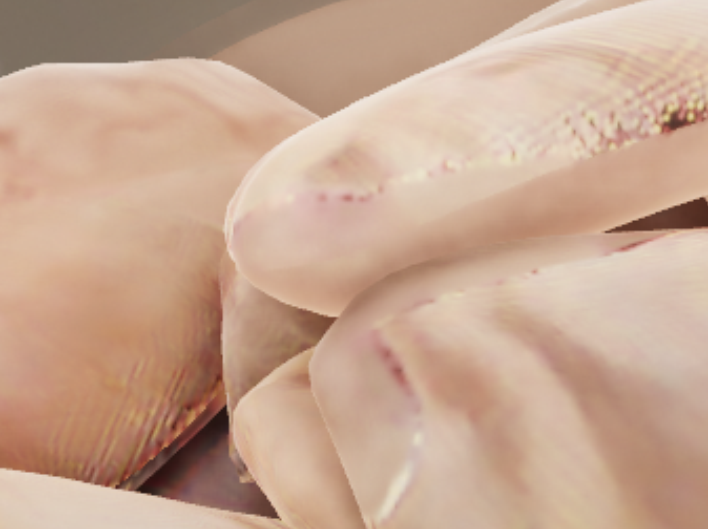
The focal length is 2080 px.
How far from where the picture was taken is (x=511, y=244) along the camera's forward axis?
0.173 metres

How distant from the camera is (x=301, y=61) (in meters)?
0.252

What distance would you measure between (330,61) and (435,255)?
0.276 ft

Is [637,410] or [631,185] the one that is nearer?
[637,410]

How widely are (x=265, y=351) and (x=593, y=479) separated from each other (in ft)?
0.168

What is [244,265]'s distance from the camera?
171mm

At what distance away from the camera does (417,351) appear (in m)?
0.161

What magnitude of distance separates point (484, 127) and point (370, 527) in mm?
34

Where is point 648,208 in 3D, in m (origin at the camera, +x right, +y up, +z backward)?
(0.027, 0.005, -0.187)

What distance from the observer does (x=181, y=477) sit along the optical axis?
0.665 feet

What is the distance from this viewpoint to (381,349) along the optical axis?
0.163 meters

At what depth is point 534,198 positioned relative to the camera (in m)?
0.173

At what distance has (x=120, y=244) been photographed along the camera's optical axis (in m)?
0.209

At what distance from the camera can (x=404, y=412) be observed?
0.159 metres

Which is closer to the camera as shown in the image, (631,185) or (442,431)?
(442,431)

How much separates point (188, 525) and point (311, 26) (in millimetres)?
103

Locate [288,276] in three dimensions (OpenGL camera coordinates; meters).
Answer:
(-0.005, -0.001, -0.170)

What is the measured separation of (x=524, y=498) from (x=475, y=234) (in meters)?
0.027

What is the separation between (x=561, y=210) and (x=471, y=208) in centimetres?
1.0

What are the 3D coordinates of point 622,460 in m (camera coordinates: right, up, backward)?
(0.020, -0.015, -0.155)
